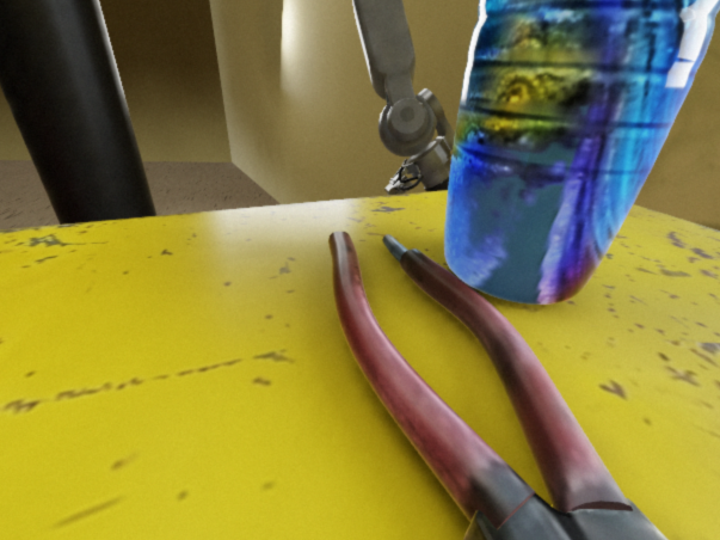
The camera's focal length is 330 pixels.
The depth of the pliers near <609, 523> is 61 mm.
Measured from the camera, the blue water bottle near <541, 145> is 107 mm away.
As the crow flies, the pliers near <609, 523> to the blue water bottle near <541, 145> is 99 mm.
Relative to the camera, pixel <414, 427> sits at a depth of 76 mm.
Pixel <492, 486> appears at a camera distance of 62 mm.
